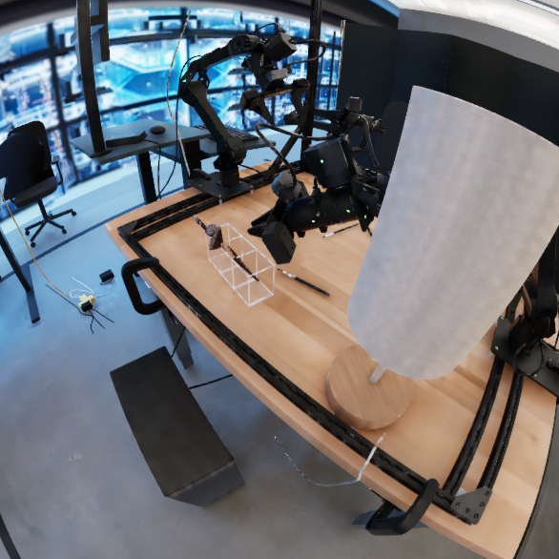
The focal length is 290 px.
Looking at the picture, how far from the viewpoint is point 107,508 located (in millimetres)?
784

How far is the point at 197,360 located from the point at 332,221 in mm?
1199

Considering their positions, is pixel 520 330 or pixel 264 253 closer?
pixel 520 330

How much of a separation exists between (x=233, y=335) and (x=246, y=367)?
0.060 m

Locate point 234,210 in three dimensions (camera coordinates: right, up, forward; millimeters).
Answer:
(-135, 206, 837)

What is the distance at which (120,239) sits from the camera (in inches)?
27.86

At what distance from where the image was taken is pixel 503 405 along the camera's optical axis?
15.36 inches

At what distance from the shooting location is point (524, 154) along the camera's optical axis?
112 millimetres

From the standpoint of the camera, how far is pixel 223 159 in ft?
2.613

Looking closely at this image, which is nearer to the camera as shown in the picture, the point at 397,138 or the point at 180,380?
the point at 180,380

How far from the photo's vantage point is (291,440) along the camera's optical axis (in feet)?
3.682

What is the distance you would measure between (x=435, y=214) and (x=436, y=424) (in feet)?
1.243

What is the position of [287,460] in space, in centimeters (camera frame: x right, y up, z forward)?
(3.7, -76.0, 105.3)

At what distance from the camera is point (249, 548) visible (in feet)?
2.490

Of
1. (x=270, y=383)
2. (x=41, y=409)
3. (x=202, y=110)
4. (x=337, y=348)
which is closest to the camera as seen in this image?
(x=270, y=383)

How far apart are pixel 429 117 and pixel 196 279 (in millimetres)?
545

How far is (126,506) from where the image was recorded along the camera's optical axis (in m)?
0.816
